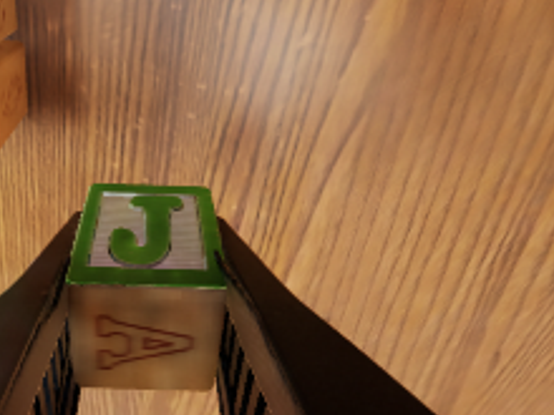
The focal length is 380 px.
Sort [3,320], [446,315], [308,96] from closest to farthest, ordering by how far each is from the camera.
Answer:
[3,320]
[308,96]
[446,315]

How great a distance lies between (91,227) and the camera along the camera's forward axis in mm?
74

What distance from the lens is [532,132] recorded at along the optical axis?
18.4cm

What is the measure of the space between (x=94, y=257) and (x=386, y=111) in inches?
4.99

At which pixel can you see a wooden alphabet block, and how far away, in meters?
(124, 265), 0.070 meters

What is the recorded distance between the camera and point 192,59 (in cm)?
12.7

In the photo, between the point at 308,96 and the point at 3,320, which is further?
the point at 308,96

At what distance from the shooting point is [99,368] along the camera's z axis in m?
0.079

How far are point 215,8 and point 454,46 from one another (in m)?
0.086

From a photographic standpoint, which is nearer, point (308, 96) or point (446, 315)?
point (308, 96)

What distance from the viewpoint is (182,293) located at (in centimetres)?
7.1

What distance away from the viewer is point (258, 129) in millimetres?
153

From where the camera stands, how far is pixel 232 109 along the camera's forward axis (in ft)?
0.473

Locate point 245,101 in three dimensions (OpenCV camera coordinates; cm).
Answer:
(-1.2, -4.0, 14.4)

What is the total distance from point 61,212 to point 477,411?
0.907ft

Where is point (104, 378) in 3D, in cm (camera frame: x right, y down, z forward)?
(-3.6, 3.4, 8.1)

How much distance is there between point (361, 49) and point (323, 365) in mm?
117

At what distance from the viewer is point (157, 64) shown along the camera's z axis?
124 mm
